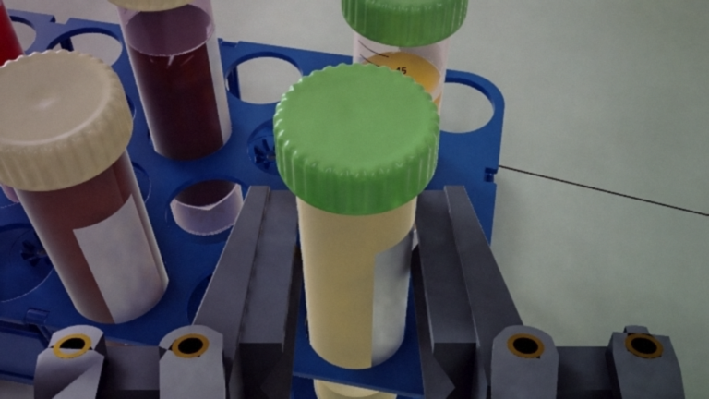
* **camera-to-dark test tube at pixel (186, 99) distance (centimeters):** 23.4
* **camera-to-point (345, 50) distance (centimeters):** 36.3
* **camera-to-point (6, 387) distance (centimeters):** 25.1
